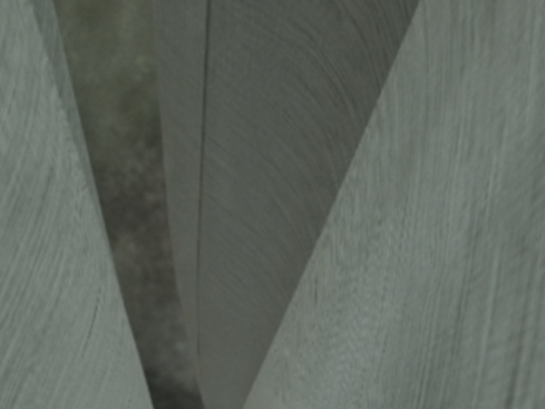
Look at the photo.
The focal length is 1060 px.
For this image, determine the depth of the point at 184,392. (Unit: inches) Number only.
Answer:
61.1
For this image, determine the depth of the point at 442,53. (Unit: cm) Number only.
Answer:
13.6
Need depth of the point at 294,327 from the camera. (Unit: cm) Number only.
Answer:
37.9
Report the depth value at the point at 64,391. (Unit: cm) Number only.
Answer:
17.7
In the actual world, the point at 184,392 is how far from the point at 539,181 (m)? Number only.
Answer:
1.505
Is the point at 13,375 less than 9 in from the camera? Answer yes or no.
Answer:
yes
